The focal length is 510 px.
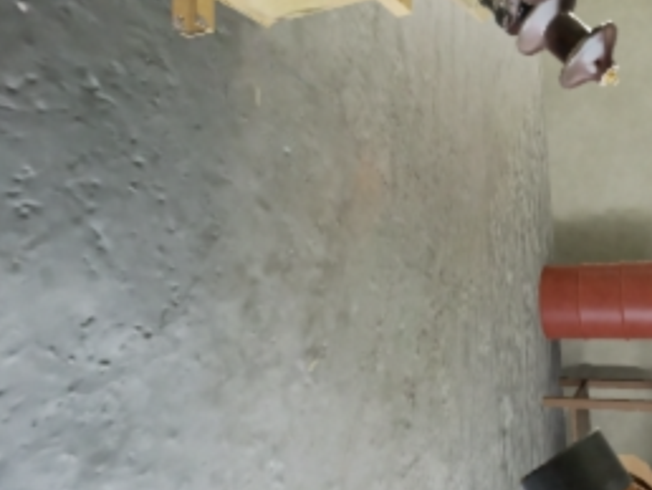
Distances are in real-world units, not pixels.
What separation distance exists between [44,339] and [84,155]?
0.993 feet

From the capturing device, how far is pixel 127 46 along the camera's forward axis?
1094 mm

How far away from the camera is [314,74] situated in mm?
1518

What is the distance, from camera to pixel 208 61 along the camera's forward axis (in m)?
1.233

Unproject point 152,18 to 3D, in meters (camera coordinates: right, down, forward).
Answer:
(-0.291, -0.455, 1.134)

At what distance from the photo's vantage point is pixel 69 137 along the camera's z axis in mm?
1015

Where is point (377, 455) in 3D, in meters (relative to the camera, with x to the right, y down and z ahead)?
(0.221, 0.660, 1.703)

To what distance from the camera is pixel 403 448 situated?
5.991ft

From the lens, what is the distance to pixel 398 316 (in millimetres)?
1837

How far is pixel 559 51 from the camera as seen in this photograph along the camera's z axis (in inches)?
30.17

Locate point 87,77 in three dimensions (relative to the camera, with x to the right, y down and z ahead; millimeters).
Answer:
(-360, -300, 1038)

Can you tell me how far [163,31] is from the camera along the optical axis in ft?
3.773

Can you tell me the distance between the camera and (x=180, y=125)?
1.176m
